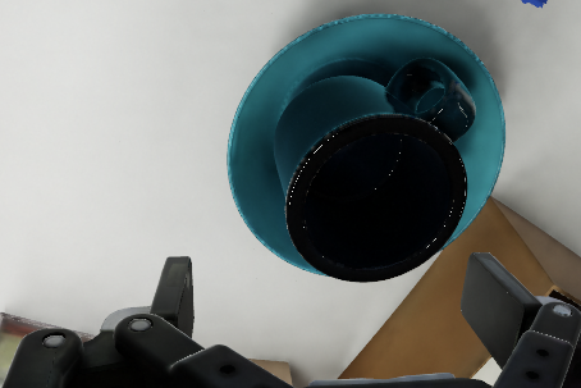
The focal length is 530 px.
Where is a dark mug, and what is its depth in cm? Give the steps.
Location: (344, 172)
Endpoints: (363, 78), (402, 275)
Size in pixels = sqrt((402 - 363)^2 + (275 - 78)^2) = 201 px
Physical size ≈ 12.2 cm
Distance = focal length * physical size / size in pixels = 530 * 12.2 / 201 = 32.2 cm
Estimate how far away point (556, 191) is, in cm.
40.6
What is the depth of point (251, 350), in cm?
48.4
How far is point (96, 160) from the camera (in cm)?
36.9
